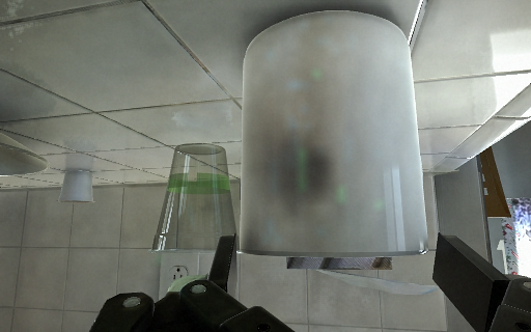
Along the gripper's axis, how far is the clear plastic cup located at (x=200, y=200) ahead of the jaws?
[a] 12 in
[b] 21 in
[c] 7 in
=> c
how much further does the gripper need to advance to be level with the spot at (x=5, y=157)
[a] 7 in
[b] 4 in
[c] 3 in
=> a
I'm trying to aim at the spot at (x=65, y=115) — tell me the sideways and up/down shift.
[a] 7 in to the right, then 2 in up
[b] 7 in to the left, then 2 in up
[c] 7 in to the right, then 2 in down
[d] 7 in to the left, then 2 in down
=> b
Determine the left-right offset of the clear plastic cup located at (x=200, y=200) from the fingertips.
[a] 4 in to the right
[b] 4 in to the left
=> b
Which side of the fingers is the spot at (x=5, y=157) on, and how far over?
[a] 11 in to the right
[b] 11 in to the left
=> b
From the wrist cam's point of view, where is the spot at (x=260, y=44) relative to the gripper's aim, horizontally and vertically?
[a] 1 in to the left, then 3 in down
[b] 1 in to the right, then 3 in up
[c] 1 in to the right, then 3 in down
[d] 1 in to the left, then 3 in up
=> d
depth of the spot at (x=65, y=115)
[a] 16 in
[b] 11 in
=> b
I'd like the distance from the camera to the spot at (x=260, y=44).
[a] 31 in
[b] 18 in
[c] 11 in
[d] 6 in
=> d
